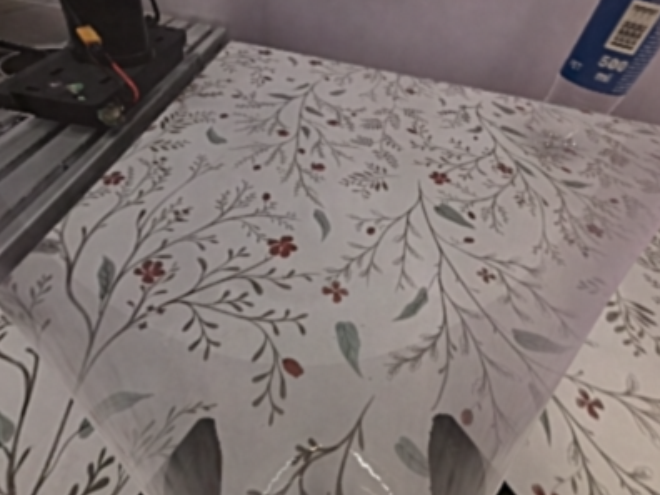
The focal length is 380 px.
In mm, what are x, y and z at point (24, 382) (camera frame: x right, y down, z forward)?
(-130, 57, 155)

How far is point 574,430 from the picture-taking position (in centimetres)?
18.6

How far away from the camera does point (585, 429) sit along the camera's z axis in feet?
0.616

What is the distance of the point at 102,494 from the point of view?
0.438 feet

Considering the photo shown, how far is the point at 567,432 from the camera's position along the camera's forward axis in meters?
0.185

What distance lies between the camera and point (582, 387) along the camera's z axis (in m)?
0.205

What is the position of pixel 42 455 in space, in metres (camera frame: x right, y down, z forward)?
(-0.109, 0.079, 0.138)

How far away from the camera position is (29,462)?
5.34 inches

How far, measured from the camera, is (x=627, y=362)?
0.729 ft

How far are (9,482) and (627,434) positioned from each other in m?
0.265

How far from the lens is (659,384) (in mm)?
215

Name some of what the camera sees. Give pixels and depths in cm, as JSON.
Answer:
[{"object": "clear bottle", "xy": [397, 212], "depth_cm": 8.0}]
